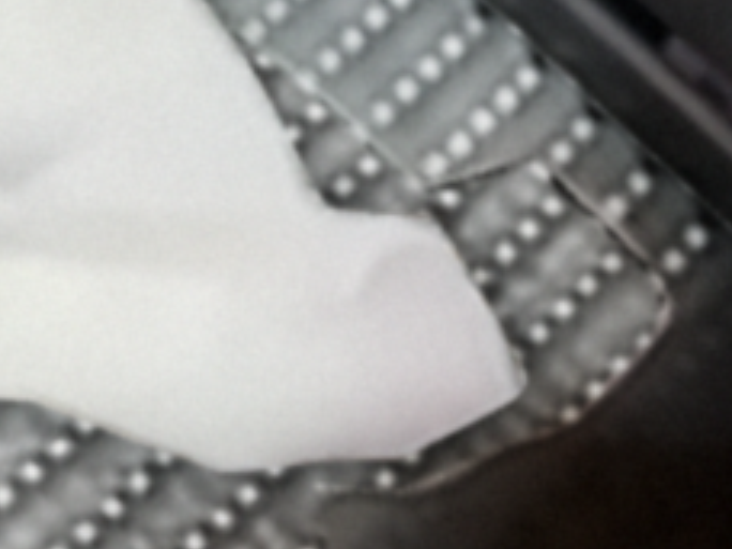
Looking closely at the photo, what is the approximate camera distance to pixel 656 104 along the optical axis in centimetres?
14.3

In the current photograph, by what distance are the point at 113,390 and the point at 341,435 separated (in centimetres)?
2.6

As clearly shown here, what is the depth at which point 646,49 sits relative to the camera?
0.142 m

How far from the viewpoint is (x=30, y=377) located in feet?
0.443

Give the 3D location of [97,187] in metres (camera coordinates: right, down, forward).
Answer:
(-0.031, -0.010, 0.143)

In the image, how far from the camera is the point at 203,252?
14.1 cm

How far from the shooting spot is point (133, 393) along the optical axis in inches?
5.35

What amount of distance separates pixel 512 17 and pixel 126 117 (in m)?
0.048

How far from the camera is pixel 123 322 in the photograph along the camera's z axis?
13.7 centimetres

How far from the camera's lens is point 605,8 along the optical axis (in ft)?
0.471

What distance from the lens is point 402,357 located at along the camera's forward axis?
0.139 meters

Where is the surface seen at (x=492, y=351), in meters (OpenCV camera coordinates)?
(0.014, 0.009, 0.138)
